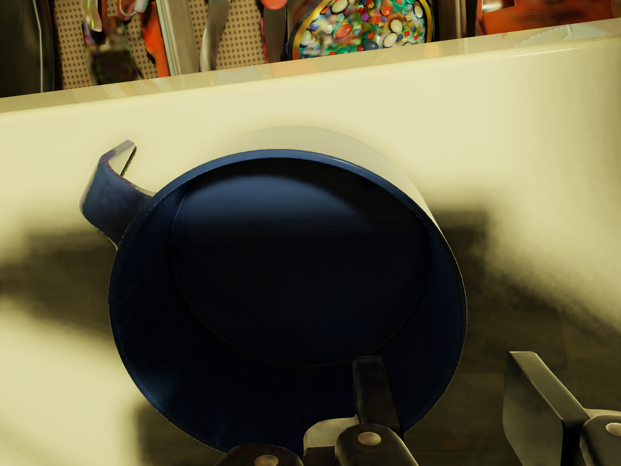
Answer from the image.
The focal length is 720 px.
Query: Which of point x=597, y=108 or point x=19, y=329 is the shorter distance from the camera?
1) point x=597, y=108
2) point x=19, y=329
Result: 1
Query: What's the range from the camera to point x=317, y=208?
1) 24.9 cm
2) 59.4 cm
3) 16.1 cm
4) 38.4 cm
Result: 1
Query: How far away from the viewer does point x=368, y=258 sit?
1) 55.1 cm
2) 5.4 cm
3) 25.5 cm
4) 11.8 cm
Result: 3
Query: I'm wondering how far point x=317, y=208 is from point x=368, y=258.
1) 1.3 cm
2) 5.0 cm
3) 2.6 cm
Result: 3
